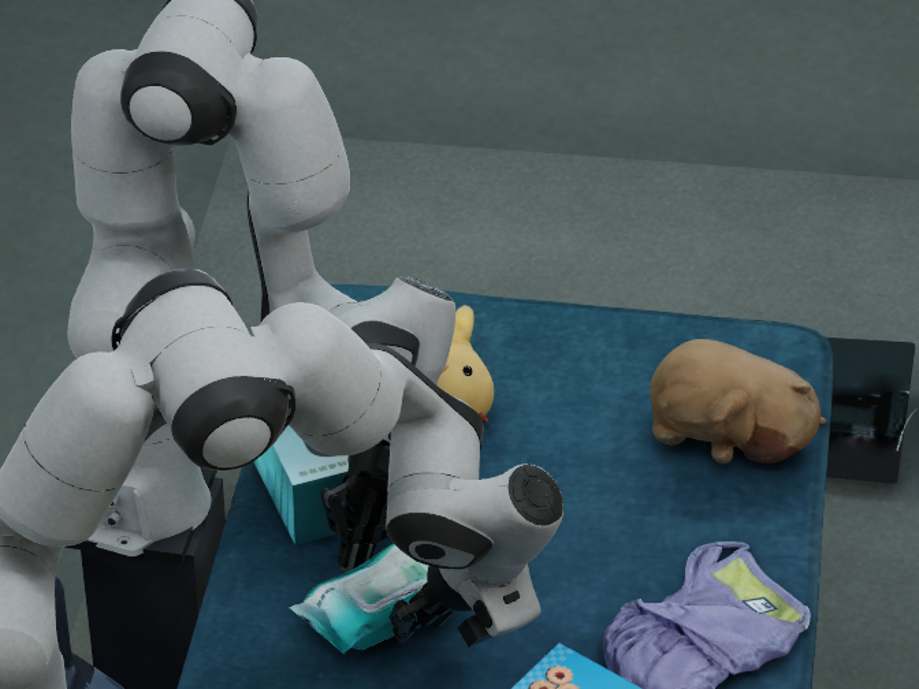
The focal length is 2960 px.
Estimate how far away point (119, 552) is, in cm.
348.0
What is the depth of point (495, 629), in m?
3.177
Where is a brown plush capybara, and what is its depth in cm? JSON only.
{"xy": [771, 399], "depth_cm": 354.5}
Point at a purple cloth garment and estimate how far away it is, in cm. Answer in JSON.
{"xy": [733, 622], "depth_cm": 334.4}
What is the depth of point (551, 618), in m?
3.398
